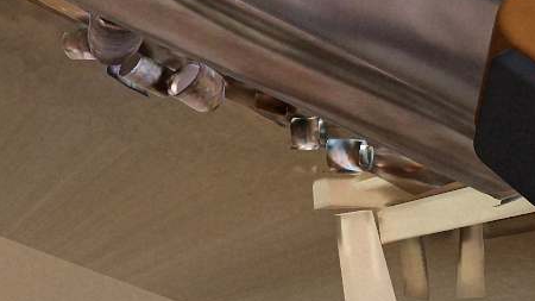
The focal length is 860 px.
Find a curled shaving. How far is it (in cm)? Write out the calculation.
Position in the image: (190, 89)
Endpoints: (174, 72), (222, 101)
Apparent size = √((222 − 174)² + (101 − 72)²) = 56 px
Physical size ≈ 2.6 cm
Depth = focal length × physical size / apparent size = 860 × 2.6 / 56 = 39.9 cm
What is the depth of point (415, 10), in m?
0.255
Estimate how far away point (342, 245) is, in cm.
203.2
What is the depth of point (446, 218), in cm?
176.6
